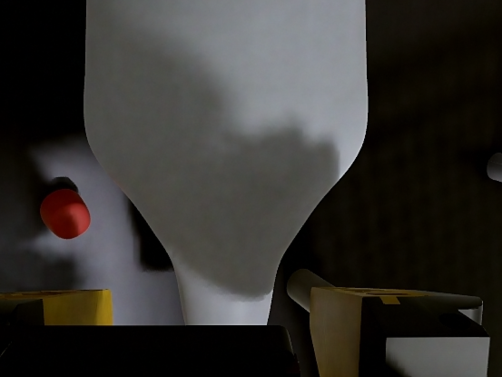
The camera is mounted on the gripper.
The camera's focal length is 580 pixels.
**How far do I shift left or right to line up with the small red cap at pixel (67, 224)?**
Just about 5.1 cm left.

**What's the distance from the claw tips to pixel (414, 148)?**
16.4 cm, roughly.

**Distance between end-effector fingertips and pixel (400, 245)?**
That's about 16.2 cm.

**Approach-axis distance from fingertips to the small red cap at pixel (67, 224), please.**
2.1 cm ahead.

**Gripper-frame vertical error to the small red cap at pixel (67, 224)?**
Target offset 2.2 cm up.

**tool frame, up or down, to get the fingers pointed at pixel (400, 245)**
Shift down.

